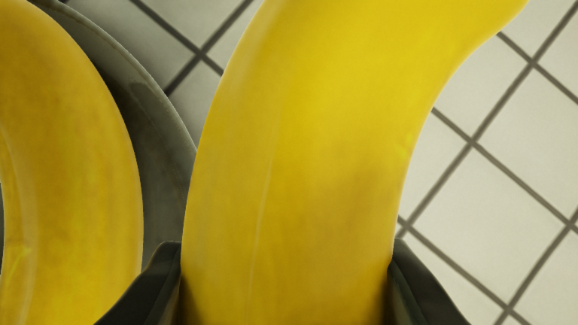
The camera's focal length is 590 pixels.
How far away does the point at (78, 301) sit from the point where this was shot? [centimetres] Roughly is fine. It's about 15 centimetres away.
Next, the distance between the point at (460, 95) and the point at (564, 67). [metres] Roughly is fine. About 0.04 metres apart.
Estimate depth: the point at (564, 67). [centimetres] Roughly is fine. It's about 22 centimetres away.
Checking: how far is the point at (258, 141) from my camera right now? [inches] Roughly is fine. It's 4 inches away.
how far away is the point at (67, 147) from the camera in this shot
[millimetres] Somewhere near 153 millimetres.
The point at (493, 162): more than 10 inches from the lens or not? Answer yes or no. no
